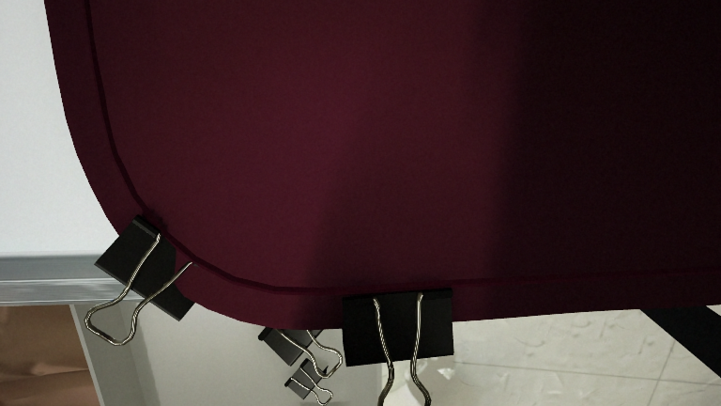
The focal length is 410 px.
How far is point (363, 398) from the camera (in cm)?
20.9
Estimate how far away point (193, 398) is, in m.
0.209
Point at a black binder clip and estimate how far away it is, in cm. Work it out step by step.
Pixel: (427, 335)
Opposite edges: (343, 349), (453, 346)
Size in the image = sqrt((453 - 343)^2 + (349 - 346)^2) = 110 px
Physical size: about 2.1 cm
Depth = focal length * physical size / size in the image = 410 * 2.1 / 110 = 7.8 cm
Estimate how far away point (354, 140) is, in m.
0.079
